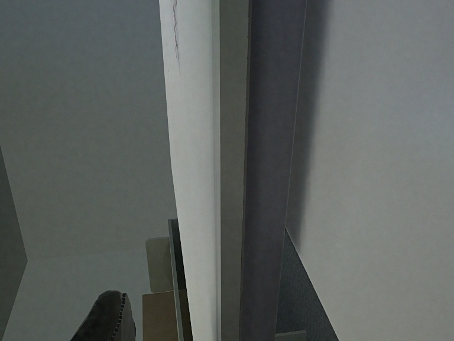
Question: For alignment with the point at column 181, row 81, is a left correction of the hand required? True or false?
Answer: true

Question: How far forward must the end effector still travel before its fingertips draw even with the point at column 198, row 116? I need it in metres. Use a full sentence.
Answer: The approach-axis offset between the TCP and the point at column 198, row 116 is 0.016 metres.

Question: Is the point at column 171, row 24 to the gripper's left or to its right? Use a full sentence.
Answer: Aligning the TCP with the point at column 171, row 24 requires a shift to the left.

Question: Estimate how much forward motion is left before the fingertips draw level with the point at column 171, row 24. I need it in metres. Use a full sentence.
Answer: Depth-wise, along the approach, the point at column 171, row 24 lies in front of the fingers by 0.094 metres.

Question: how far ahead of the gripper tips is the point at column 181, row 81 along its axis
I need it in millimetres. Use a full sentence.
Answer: Ignoring sideways offset, the point at column 181, row 81 is ahead of the fingertips along the gripper's pointing direction by 62 millimetres.

